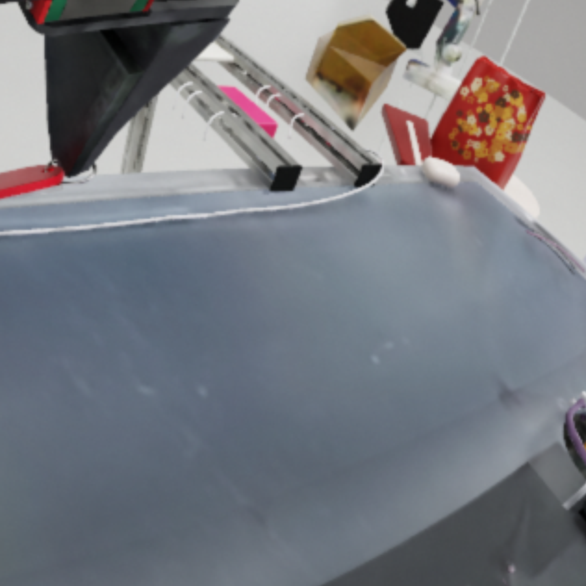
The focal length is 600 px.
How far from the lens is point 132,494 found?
30.6 centimetres

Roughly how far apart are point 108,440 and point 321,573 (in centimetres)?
14.3

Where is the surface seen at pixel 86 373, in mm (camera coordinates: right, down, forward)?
(-128, 51, 356)

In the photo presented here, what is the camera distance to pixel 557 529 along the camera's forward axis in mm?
390

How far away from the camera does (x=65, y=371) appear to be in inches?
13.82

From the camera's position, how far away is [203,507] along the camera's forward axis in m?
0.32

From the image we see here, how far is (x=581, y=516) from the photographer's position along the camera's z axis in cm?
40.7

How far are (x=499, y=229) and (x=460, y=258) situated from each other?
0.14 m

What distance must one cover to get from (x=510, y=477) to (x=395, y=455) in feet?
0.32

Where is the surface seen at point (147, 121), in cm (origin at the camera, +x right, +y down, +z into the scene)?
(-24.5, -29.5, 97.8)

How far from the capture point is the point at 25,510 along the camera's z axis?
273mm

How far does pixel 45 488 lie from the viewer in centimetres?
28.8

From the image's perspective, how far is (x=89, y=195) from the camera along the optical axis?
0.50 meters

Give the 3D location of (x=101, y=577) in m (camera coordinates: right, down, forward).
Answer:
(-0.090, 0.142, 0.263)

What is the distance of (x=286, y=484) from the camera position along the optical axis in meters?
0.35

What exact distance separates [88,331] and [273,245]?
0.672 feet

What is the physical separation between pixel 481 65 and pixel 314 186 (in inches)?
18.48
